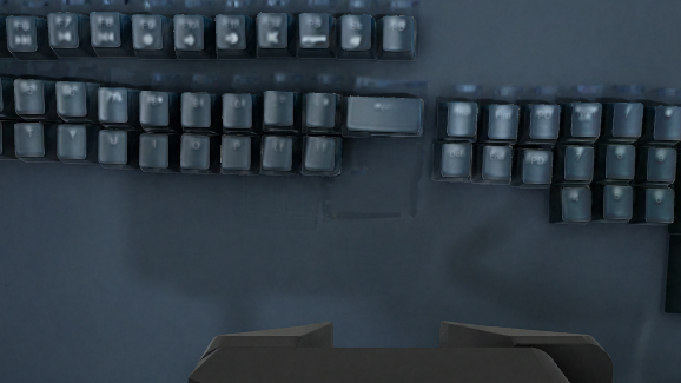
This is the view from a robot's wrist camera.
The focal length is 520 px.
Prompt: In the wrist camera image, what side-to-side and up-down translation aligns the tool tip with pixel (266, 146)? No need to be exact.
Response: 5 centimeters left and 6 centimeters up in the gripper's own frame.

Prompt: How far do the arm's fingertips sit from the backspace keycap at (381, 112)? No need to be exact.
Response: Close to 10 centimeters.

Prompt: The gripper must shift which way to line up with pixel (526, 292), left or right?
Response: Right, no doubt.

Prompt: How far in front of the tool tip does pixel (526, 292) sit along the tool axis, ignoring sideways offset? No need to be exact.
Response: 6 centimeters more.

